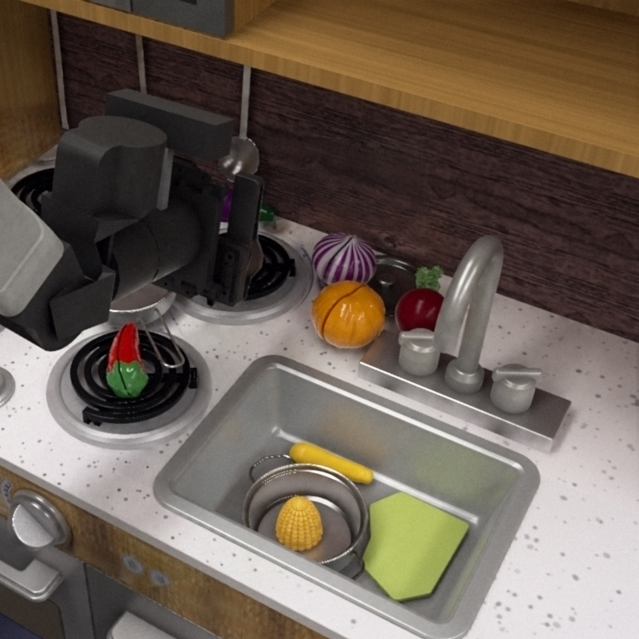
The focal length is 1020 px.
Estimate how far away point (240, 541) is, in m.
0.735
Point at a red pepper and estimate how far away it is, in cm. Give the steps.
Position in the image: (127, 349)
Edges: (107, 365), (141, 357)
Size in pixels = sqrt((141 - 107)**2 + (365 - 357)**2) = 35 px
Actual size ~ 2.7 cm
Distance = focal length * actual size / size in pixels = 1020 * 2.7 / 35 = 78.7 cm
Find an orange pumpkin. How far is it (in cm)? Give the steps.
Position in the image: (343, 315)
Edges: (310, 314), (384, 314)
Size in pixels = 384 - 310 = 74 px
Actual size ~ 6.3 cm
Distance = focal length * actual size / size in pixels = 1020 * 6.3 / 74 = 86.8 cm
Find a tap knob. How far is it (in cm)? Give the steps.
Position in the image: (423, 357)
Edges: (419, 328), (419, 375)
Size in pixels = 375 - 328 = 47 px
Actual size ~ 3.9 cm
Distance = focal length * actual size / size in pixels = 1020 * 3.9 / 47 = 84.6 cm
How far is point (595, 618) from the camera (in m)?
0.691
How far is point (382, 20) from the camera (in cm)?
73.4
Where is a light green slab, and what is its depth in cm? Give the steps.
Position in the image: (408, 537)
Edges: (370, 531), (445, 569)
Size in pixels = sqrt((445 - 370)**2 + (569 - 531)**2) = 84 px
Actual size ~ 6.4 cm
Distance = focal length * actual size / size in pixels = 1020 * 6.4 / 84 = 77.7 cm
